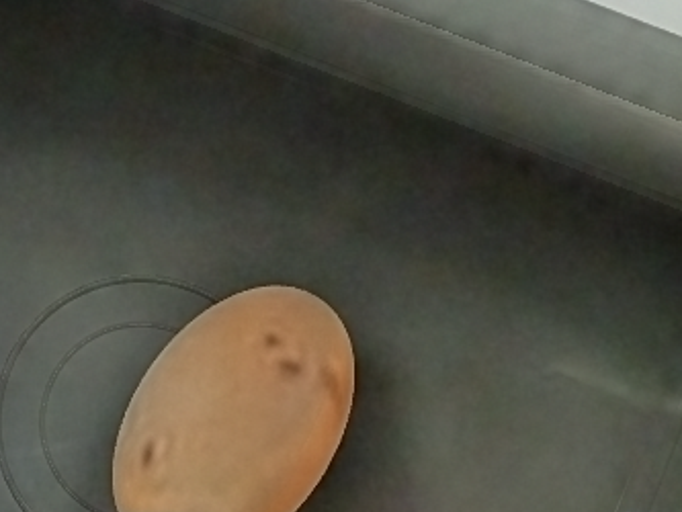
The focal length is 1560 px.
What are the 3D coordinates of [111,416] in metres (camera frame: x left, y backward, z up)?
(0.044, -0.304, -0.031)

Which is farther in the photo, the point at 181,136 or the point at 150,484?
the point at 181,136

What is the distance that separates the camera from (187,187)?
30.2cm

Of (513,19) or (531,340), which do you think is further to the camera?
(531,340)

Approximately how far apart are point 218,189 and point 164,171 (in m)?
0.011

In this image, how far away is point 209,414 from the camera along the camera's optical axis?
268 mm

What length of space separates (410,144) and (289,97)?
0.025 m

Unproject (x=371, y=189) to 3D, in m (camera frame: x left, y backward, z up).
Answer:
(-0.006, -0.300, 0.013)

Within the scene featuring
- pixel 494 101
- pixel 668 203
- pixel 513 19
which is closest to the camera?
pixel 513 19

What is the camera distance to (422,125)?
299mm

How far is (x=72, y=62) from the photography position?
0.303 metres

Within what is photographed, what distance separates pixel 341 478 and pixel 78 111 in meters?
0.087

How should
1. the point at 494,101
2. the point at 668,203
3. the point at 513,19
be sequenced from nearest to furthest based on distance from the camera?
the point at 513,19
the point at 494,101
the point at 668,203

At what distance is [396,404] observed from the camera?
0.301 m

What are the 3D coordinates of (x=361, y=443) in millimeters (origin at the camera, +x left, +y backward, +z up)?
(-4, -301, -36)

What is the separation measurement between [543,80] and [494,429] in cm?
8.9

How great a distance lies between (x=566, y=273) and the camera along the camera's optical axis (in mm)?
298

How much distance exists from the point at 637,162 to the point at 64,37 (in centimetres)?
11.3

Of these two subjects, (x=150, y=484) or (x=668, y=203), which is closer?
(x=150, y=484)

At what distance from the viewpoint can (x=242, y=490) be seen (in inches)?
10.61

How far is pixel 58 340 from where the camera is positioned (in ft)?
1.000

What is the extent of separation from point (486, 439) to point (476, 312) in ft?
0.081

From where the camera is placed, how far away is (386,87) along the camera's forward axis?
29.5cm
